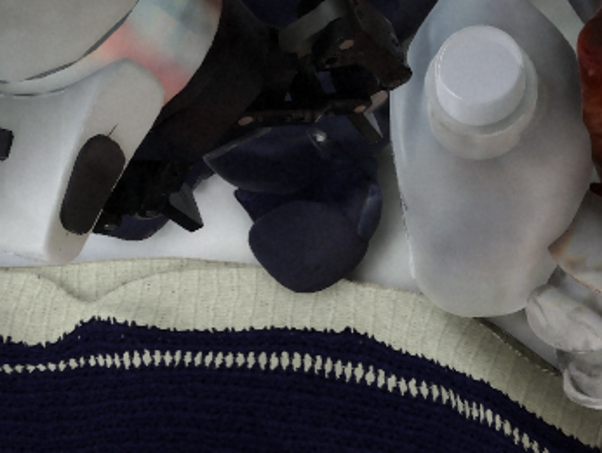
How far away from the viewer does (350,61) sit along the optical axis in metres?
0.483

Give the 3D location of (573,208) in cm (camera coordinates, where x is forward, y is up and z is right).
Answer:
(72.7, 1.1, 15.7)

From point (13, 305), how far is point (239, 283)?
0.561 ft

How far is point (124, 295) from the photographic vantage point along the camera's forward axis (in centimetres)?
93.3

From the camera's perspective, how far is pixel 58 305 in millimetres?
937

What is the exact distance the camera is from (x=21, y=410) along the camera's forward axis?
2.999ft

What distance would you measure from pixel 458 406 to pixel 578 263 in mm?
171

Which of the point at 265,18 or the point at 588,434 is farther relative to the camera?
the point at 265,18

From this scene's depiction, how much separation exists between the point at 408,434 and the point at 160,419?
0.172 m

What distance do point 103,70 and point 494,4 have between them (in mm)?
376

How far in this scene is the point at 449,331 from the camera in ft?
2.844

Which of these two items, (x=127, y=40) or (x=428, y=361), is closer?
(x=127, y=40)

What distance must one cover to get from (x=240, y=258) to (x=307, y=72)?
44.0 centimetres

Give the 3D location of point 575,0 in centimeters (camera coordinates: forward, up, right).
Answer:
(81.4, 14.6, 17.7)

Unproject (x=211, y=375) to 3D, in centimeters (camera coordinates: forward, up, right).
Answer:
(88.8, -10.5, -6.3)

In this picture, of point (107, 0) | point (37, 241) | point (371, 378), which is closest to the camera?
point (107, 0)

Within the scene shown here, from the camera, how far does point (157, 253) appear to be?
0.950 m

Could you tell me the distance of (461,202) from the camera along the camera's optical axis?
2.292 ft

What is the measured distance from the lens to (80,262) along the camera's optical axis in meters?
0.951

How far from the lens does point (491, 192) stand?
27.16 inches

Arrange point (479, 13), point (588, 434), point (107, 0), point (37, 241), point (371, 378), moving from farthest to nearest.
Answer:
point (371, 378) > point (588, 434) > point (479, 13) > point (37, 241) > point (107, 0)

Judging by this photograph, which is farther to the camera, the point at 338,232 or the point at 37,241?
the point at 338,232

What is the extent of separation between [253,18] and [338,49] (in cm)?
3.5
